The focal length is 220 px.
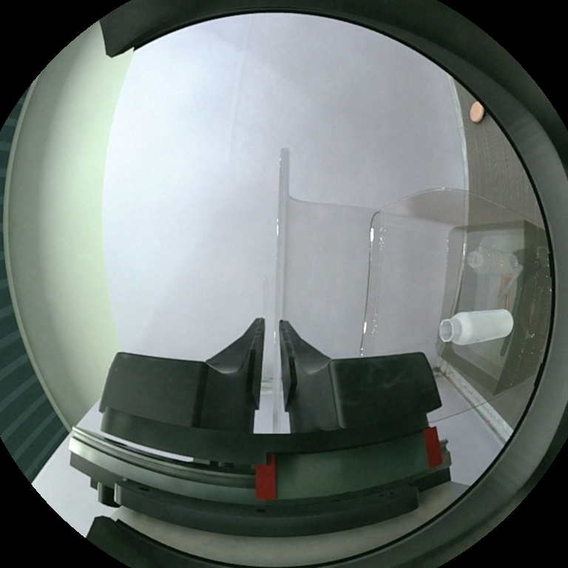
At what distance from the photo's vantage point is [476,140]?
1.019 feet

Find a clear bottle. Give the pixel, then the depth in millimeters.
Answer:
(502, 268), 195 millimeters

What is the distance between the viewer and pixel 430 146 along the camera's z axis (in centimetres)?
39.8

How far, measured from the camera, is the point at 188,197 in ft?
1.408

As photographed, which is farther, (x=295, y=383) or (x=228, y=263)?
(x=228, y=263)

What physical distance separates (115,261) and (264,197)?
41.4cm

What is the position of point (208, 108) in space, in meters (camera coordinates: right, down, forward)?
(-0.173, -0.401, 0.376)

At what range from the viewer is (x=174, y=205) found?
43.3cm

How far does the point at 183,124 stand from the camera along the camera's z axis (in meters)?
0.383

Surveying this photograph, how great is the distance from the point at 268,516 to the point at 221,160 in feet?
1.670

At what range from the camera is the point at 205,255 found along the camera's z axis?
18.20 inches

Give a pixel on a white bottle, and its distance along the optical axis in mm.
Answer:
[454,331], 205 mm

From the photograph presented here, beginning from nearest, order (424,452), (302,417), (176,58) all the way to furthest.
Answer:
(424,452)
(302,417)
(176,58)

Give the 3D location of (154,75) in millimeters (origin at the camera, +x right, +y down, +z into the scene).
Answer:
(-348, -559, 332)

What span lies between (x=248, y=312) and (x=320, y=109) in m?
0.494

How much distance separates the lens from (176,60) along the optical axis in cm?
32.4

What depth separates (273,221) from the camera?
44.7 cm

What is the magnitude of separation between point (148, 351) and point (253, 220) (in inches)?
18.02

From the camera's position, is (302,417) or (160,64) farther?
(160,64)
